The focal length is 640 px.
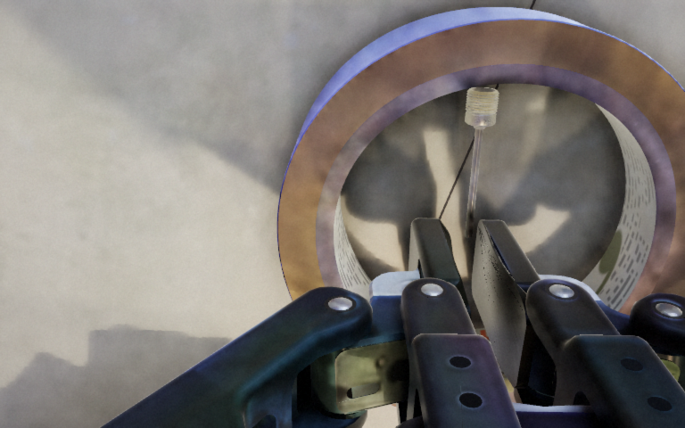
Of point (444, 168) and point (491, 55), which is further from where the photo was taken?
point (444, 168)

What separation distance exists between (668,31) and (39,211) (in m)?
0.162

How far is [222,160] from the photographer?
0.163m

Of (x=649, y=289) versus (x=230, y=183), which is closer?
(x=649, y=289)

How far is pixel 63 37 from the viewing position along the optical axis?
0.152 meters

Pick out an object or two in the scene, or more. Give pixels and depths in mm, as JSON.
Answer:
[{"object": "ribbed cylinder", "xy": [479, 98], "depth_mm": 150}]

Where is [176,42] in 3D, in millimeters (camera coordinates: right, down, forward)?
(-39, -41, 153)

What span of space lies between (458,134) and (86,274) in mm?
106

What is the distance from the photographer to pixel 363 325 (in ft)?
0.381

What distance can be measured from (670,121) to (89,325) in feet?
0.509

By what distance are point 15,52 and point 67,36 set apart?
1.3cm

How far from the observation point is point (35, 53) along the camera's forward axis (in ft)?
0.504

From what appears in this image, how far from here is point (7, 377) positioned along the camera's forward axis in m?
0.188

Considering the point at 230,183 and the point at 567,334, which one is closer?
the point at 567,334

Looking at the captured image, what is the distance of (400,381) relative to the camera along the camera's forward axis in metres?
0.123

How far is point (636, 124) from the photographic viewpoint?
0.132 metres

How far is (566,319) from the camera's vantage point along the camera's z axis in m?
0.115

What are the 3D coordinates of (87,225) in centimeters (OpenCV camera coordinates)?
(-6.7, 0.3, 17.0)
